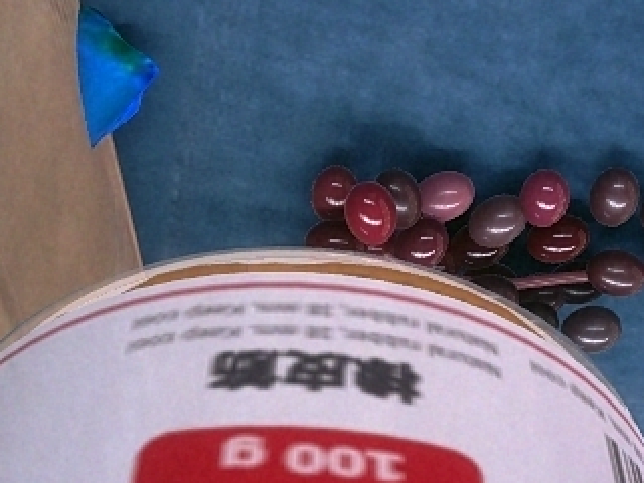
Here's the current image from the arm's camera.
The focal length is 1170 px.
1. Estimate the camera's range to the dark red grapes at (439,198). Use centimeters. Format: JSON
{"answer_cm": 39.1}
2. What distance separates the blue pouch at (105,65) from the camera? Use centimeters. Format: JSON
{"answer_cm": 36.8}
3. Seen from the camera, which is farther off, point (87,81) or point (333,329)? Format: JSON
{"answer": "point (87,81)"}
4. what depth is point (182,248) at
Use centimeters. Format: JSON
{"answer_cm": 43.3}
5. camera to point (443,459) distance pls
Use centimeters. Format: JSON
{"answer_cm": 9.4}
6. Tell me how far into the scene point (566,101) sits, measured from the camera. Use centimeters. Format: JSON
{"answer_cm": 38.8}
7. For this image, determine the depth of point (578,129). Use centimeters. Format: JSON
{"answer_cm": 39.5}
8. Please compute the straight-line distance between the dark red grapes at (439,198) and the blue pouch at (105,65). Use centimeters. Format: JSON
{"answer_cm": 11.7}
